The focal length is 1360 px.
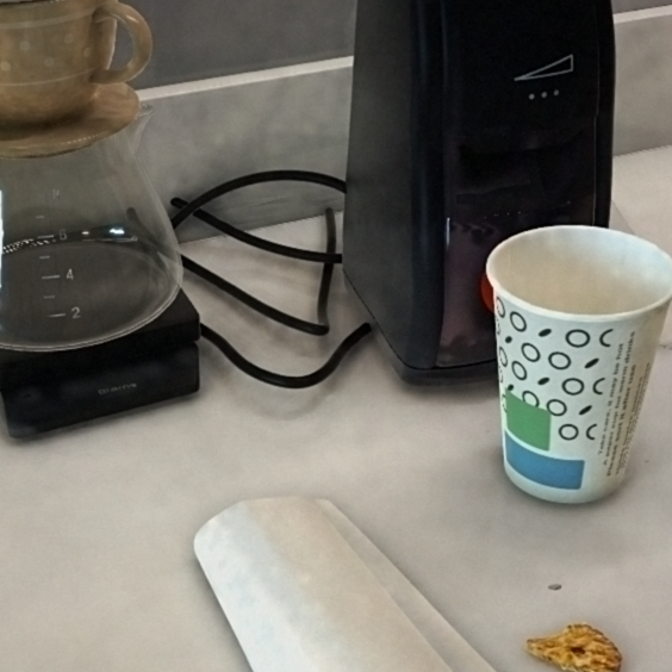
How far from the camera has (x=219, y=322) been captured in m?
0.820

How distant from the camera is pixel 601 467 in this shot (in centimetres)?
65.2

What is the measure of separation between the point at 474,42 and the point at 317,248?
259 millimetres

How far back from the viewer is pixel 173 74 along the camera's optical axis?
866 mm

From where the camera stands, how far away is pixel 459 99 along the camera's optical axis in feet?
2.223

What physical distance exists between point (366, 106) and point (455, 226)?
9.9 centimetres

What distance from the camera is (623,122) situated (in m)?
1.006

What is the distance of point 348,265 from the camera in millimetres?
823

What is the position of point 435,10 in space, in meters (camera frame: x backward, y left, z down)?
(-0.668, -0.048, -0.158)

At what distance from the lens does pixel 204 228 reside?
0.909m

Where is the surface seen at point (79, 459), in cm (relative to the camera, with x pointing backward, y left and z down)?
(-70.3, 13.2, 6.4)

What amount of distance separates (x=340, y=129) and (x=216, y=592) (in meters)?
0.402

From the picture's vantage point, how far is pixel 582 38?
68.1cm
